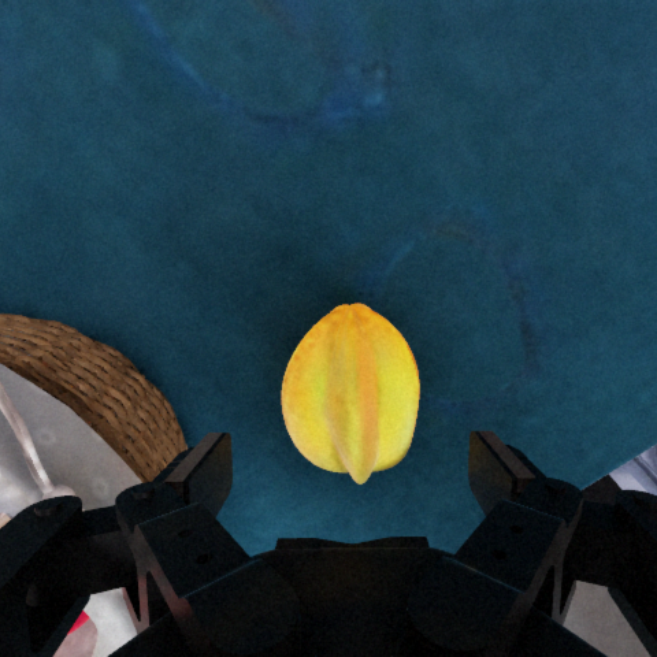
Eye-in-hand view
fingertips nearer the yellow star fruit at (372, 371) or the spot at (63, 129): The yellow star fruit at (372, 371).
the spot at (412, 3) left or right of hand: Right.
TCP to the spot at (296, 418) along tool axis: 5 cm.
lateral correction for the spot at (296, 418): Left.
the spot at (412, 3) forward separation from fingertips along the tool axis: 5 cm.
